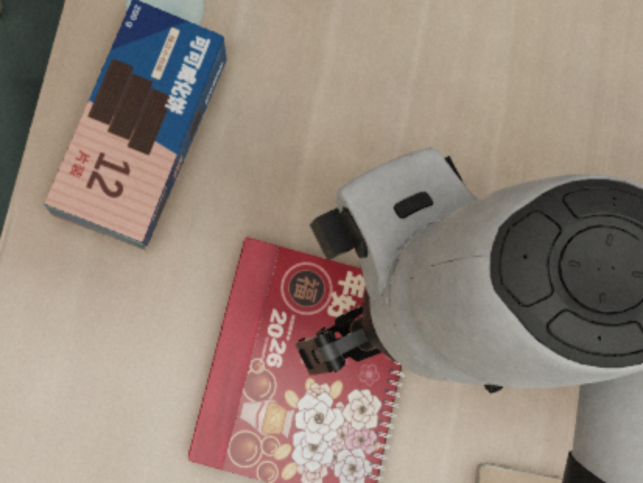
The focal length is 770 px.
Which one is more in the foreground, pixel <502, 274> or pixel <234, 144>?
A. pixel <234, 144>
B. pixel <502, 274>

B

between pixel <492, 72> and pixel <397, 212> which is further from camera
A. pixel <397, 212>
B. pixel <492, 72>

B

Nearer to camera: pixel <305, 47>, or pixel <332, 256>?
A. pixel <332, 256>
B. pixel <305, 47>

A

